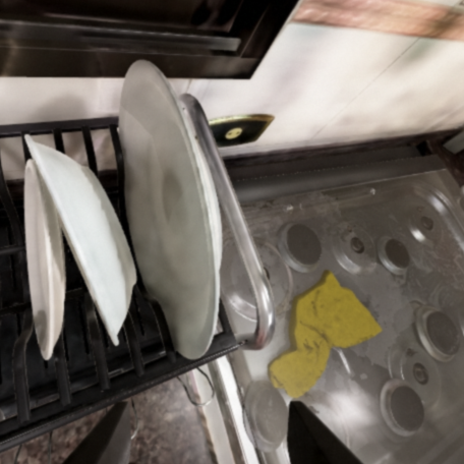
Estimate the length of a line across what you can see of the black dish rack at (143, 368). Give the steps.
Actual size ≈ 29.9 cm
Edges: (11, 124), (50, 463)
Size in pixels = √((50 − 11)² + (463 − 124)²) = 341 px
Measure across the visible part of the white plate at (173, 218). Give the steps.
Actual size ≈ 20.7 cm
Edges: (142, 60), (201, 355)
Size in pixels = √((201 − 142)² + (355 − 60)²) = 301 px
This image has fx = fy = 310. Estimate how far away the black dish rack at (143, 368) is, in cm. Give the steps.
Distance from the camera = focal length × actual size / size in pixels = 310 × 29.9 / 341 = 27.2 cm
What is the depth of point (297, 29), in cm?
34.6
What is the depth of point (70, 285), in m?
0.438
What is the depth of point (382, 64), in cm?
47.0
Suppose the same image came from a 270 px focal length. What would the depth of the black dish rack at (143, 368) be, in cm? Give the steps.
Distance from the camera = focal length × actual size / size in pixels = 270 × 29.9 / 341 = 23.7 cm
